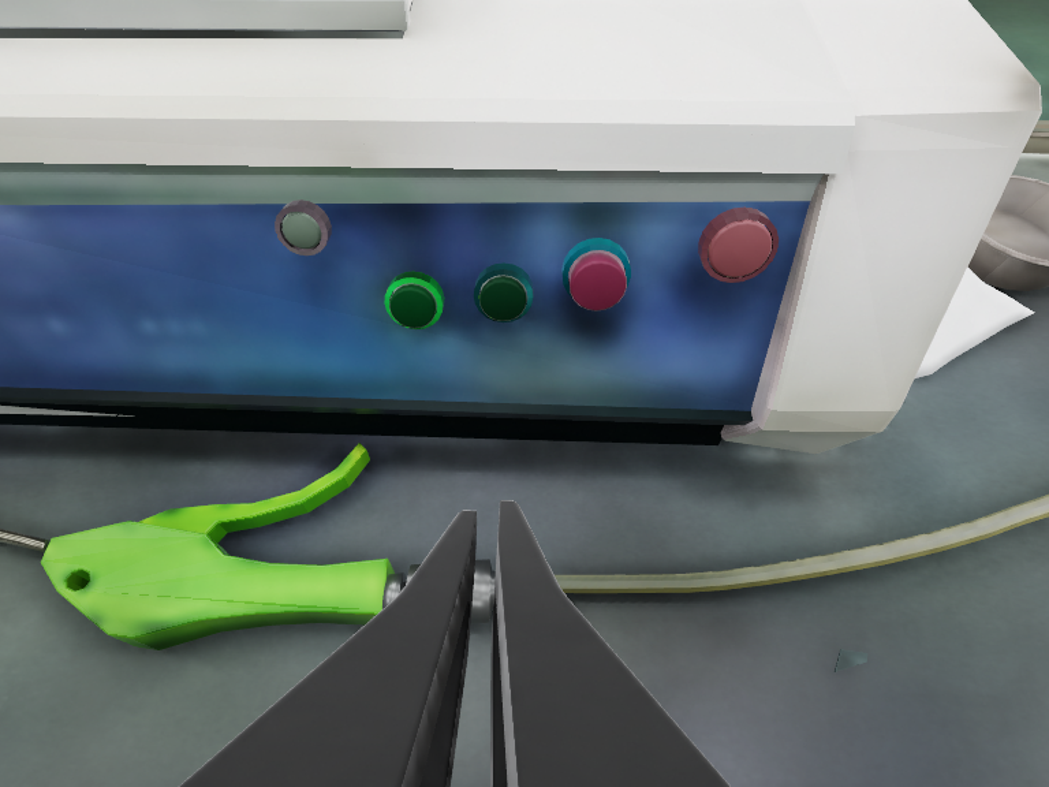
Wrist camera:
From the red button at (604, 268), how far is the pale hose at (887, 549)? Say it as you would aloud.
seventeen centimetres
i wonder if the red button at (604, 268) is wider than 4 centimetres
no
